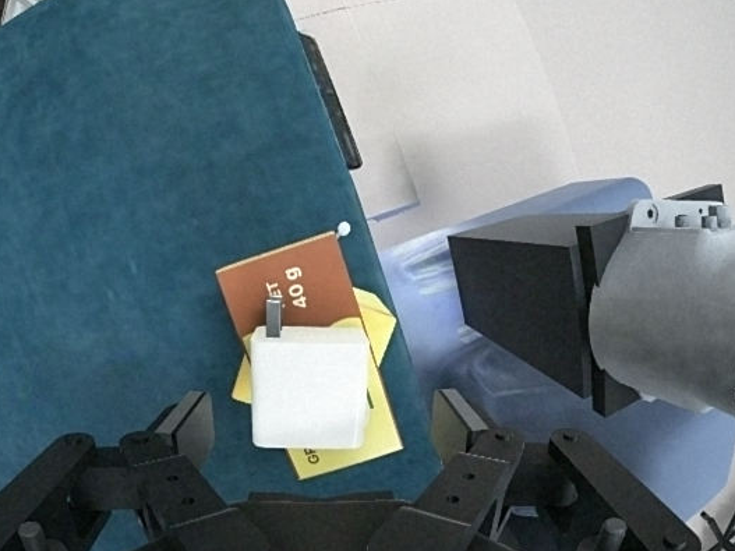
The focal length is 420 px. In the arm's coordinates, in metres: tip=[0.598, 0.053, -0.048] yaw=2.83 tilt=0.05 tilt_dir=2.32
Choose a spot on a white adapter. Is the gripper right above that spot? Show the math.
White adapter: pixel (293, 370)
Spot straight below the gripper: (320, 389)
Gap right in the picture ≈ -0.010 m
Gap up in the picture ≈ 0.009 m
Picture right, in the arm's axes = (cos(yaw), sin(yaw)) = (cos(2.83), sin(2.83)) = (-0.952, 0.307)
Picture up, in the arm's axes = (-sin(yaw), cos(yaw)) = (-0.307, -0.952)
Move = gap right * picture right + gap up * picture up = -0.010 * (-0.952, 0.307) + 0.009 * (-0.307, -0.952) = (0.007, -0.012) m
Target = tip + move = (0.598, 0.053) + (0.007, -0.012) = (0.605, 0.041) m
Length of the move = sqrt(0.007^2 + (-0.012)^2) = 0.014 m
Lined up (within 0.02 m)? 0.014 < 0.02, so yes
